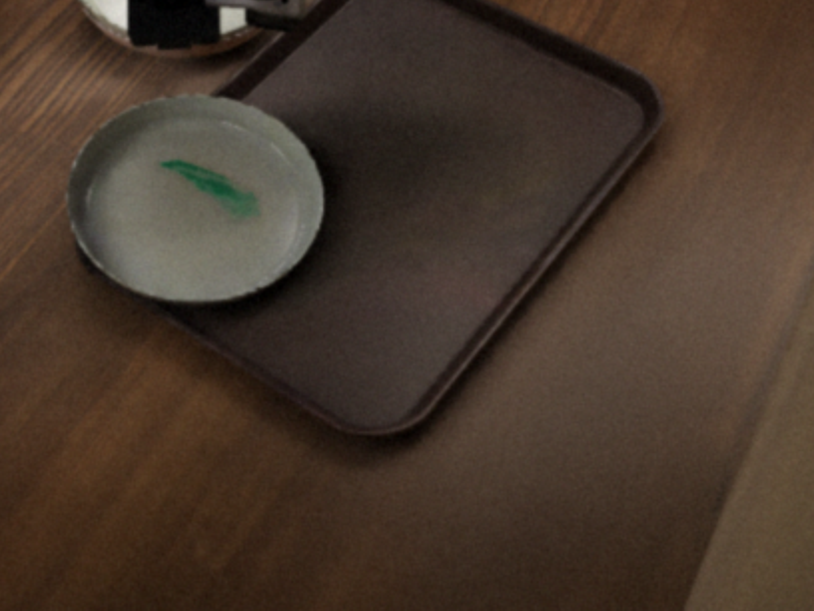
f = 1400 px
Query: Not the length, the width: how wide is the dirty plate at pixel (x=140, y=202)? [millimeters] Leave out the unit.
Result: 185
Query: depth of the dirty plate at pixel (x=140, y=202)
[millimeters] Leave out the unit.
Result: 1021
